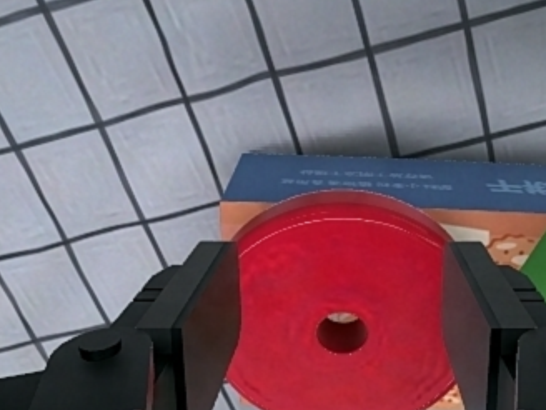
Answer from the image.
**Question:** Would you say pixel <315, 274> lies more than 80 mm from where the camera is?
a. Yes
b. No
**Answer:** a. Yes

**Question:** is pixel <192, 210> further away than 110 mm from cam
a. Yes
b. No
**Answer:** a. Yes

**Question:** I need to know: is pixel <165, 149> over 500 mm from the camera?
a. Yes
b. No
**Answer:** b. No

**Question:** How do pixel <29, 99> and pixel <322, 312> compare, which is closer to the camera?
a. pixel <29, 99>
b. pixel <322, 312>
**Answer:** b. pixel <322, 312>

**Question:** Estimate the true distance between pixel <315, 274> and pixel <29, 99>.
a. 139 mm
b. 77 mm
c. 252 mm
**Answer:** a. 139 mm

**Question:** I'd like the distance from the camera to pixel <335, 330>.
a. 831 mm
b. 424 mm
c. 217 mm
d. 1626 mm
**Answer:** c. 217 mm

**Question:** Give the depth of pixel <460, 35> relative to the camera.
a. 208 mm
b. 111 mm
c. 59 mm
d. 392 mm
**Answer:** a. 208 mm

